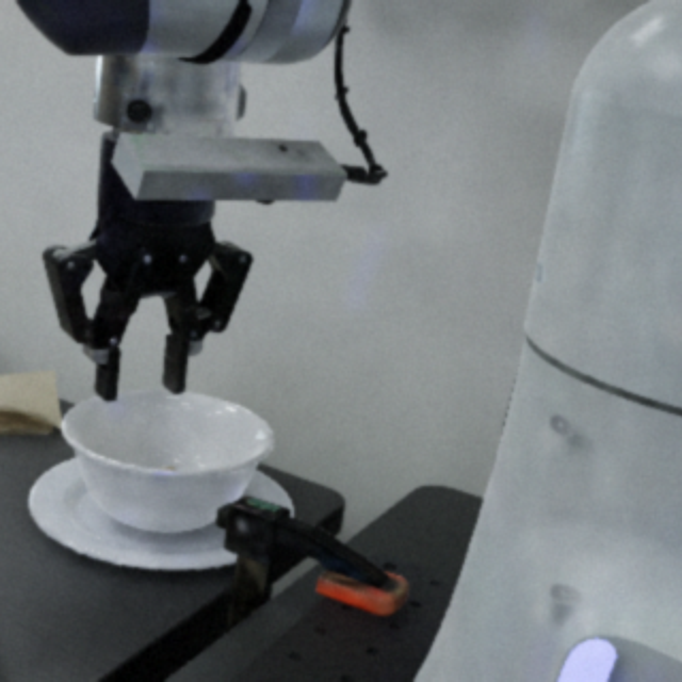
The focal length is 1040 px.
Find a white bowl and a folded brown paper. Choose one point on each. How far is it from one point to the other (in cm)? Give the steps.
White bowl: pixel (180, 435), depth ≈ 78.2 cm
Folded brown paper: pixel (37, 395), depth ≈ 88.6 cm
Offset across the image ≈ 13.6 cm
Depth offset = 88.6 - 78.2 = 10.4 cm
Distance = √(offset across the image² + depth offset²) = √(13.6² + 10.4²) = 17.1 cm
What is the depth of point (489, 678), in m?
0.28
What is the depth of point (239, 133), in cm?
92.2
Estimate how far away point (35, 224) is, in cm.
106.4
